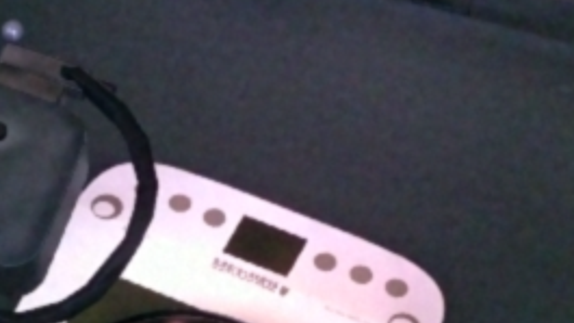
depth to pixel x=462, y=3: 43.1 inches
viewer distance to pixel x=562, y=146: 42.2 inches
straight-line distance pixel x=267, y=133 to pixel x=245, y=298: 3.6 inches
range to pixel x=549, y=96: 42.6 inches
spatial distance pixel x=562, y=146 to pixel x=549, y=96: 0.9 inches
